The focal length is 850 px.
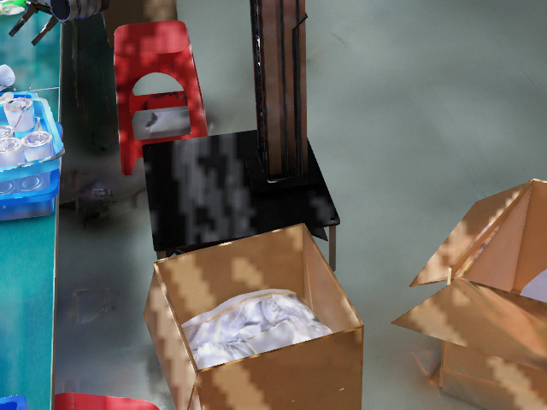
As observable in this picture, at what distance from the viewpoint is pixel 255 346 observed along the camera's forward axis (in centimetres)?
211.1

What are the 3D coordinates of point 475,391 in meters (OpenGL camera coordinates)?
(0.511, -0.472, -2.150)

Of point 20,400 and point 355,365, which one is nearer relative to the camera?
point 20,400

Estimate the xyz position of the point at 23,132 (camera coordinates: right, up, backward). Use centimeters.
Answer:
(-51.8, 15.0, -176.3)

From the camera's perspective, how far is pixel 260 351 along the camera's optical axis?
2100 mm

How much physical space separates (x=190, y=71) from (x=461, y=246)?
1174mm

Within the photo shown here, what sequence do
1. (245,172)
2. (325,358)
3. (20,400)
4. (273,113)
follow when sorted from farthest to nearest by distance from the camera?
(245,172)
(273,113)
(325,358)
(20,400)

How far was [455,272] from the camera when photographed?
6.598 feet

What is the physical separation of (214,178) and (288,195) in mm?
227

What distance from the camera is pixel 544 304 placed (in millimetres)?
1871

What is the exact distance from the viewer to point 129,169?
3.011 m

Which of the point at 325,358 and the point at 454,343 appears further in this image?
the point at 454,343

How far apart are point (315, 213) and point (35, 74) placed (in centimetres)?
81.0

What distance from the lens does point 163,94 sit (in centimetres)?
320.4

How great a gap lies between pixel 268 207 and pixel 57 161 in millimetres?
801

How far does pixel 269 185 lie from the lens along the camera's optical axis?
7.816 ft

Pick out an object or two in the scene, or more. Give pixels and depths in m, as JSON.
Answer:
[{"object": "white cylinder", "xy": [32, 143], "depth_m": 1.649}, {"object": "red stool", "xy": [145, 55], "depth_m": 2.797}]

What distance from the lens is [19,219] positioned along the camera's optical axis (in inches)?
65.85
